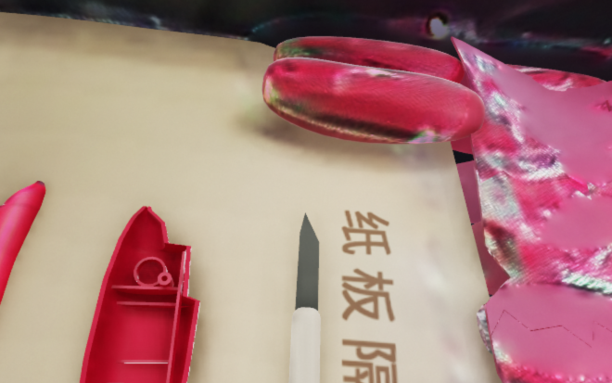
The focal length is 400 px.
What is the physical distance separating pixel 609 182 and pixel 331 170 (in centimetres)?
15.1

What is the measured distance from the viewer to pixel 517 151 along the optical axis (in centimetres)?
22.3

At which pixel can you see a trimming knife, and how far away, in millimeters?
(307, 355), 145 millimeters

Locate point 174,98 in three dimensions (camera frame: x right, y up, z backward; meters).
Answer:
(-0.083, 0.058, -0.255)

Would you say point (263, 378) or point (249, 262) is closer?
point (263, 378)

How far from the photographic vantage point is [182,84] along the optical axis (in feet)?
0.855

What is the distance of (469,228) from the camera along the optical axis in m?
0.220

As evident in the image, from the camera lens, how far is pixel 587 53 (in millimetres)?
272

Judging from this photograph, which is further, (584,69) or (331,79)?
(584,69)

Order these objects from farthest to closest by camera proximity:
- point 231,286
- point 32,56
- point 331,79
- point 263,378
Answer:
1. point 32,56
2. point 331,79
3. point 231,286
4. point 263,378

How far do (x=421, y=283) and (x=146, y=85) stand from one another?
204 millimetres

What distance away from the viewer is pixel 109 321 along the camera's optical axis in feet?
0.567

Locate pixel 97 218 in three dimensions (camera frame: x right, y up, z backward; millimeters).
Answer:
(-111, -14, -213)

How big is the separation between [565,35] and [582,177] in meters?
0.100

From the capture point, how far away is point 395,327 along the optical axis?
19.1cm

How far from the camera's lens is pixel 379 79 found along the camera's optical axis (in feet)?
0.727

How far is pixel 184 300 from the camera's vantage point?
0.587ft

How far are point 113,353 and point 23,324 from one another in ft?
0.168
